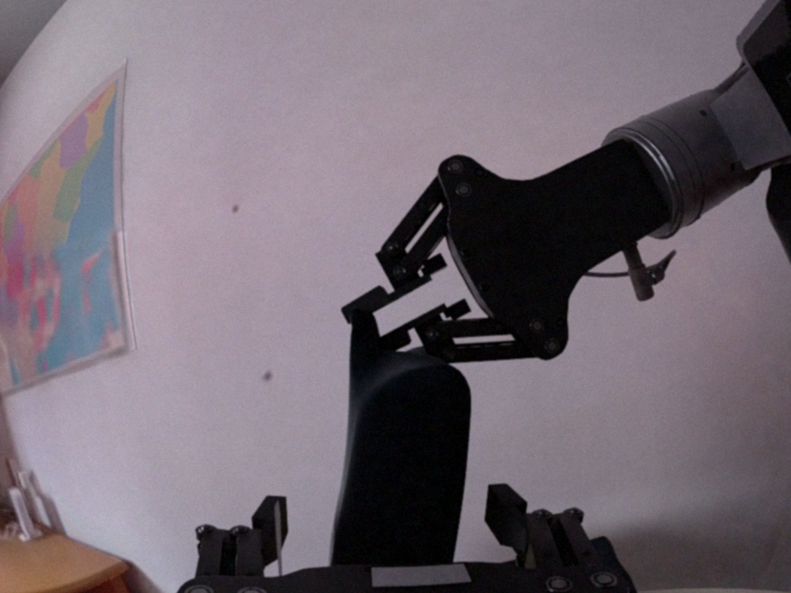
1. What is the projected distance from the fingertips to the point at (789, 240) along the approach direction?
0.010 metres.
2. Where is the point at (504, 194) left-right relative to the gripper fingers, and how far?
0.047 metres right.
3. How far does the point at (504, 194) lie from the point of view of this shot?
0.143 metres.
4. What's the z-distance of the point at (584, 169) from the camera?
0.136 metres.
5. From the wrist cam's point of view, where is the point at (789, 240) relative to the gripper's aim, horizontally and vertically?
0.262 metres right; 0.120 metres up.
6. am i left of the point at (584, 169)
Yep.
